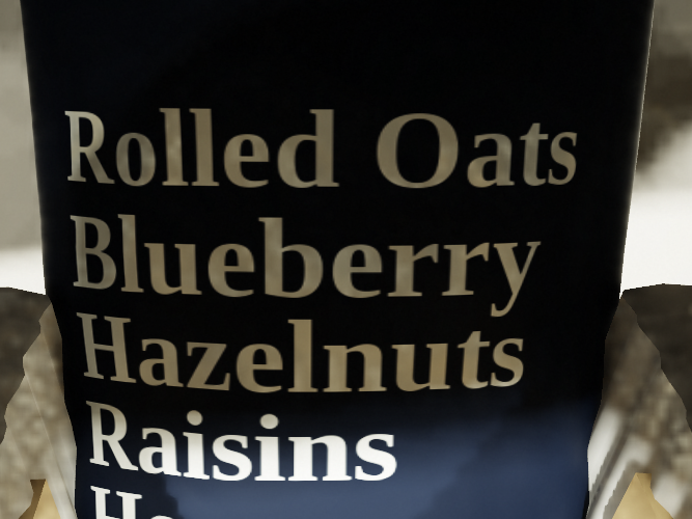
Question: What's the z-distance of point (19, 493) from the camera? [cm] Just the number.
Answer: 6.5

Question: For this image, determine the depth of point (209, 223). [cm] Just the number.
Answer: 7.5

Question: Where along the depth axis is point (38, 47), counting from the camera? [cm] Just the number.
Answer: 7.5

